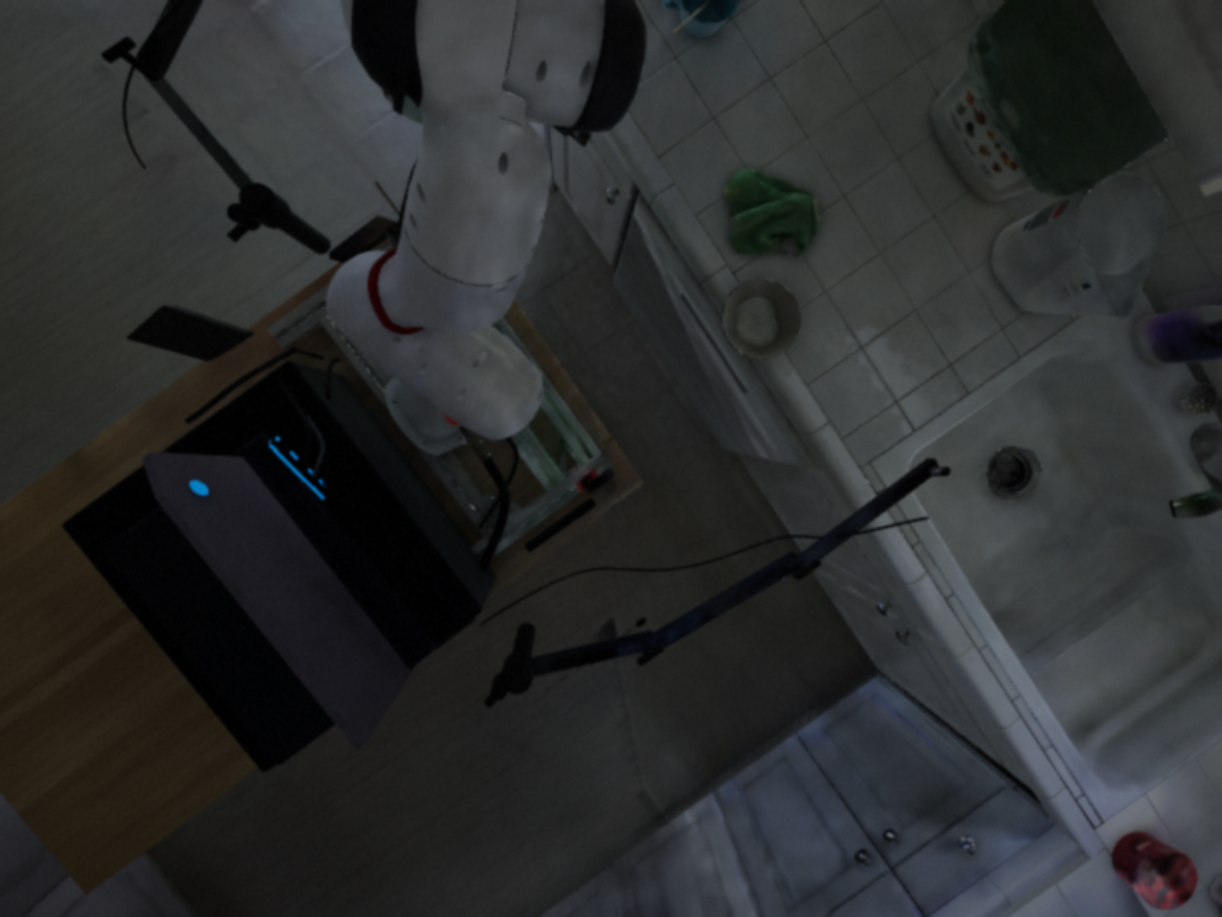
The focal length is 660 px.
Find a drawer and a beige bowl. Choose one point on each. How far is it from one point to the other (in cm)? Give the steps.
Drawer: at (1006, 822), depth: about 133.5 cm
Beige bowl: at (756, 319), depth: about 109.1 cm
Offset across the image: about 110.9 cm
Depth offset = 133.5 - 109.1 = 24.4 cm
Total distance = sqrt(offset across the image^2 + depth offset^2) = sqrt(110.9^2 + 24.4^2) = 113.6 cm
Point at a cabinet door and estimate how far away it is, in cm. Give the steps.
Location: (825, 860)
Opposite edges: (744, 871), (843, 802)
Apparent size = sqrt((843 - 744)^2 + (871 - 802)^2) = 121 px
Real size: about 29.7 cm
Depth = focal length * real size / apparent size = 660 * 29.7 / 121 = 162.0 cm
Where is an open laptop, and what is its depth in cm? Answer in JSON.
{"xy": [226, 597], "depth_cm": 87.3}
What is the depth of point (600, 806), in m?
2.089
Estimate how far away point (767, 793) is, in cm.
184.1
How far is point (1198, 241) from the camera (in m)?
1.016
